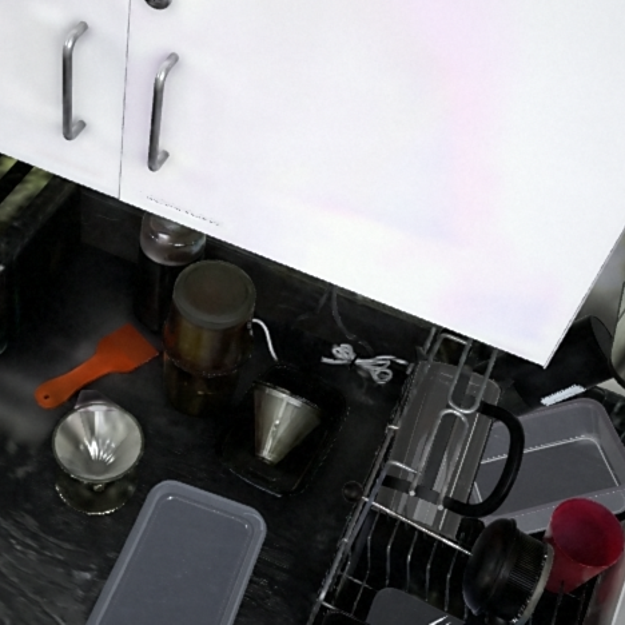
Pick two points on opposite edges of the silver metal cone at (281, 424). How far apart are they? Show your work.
True span ~ 9.7 cm
Endpoints: (264, 463), (295, 395)
Apparent span = sqrt((295 - 264)**2 + (463 - 395)**2) = 75 px
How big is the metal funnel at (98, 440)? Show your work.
True span ~ 14.6 cm
Endpoints: (98, 391), (98, 515)
Apparent span = 515 - 391 = 124 px
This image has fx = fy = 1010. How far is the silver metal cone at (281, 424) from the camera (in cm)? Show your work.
Distance from the camera = focal length * true span / apparent span = 1010 * 9.7 / 75 = 130.6 cm
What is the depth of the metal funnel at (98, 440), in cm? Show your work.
Distance from the camera = focal length * true span / apparent span = 1010 * 14.6 / 124 = 118.9 cm
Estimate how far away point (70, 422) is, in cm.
120.0
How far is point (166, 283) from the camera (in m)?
1.33
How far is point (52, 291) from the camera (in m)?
1.43
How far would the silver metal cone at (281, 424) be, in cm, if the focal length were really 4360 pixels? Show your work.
Distance from the camera = focal length * true span / apparent span = 4360 * 9.7 / 75 = 563.9 cm
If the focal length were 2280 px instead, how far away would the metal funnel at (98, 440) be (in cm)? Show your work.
Distance from the camera = focal length * true span / apparent span = 2280 * 14.6 / 124 = 268.5 cm
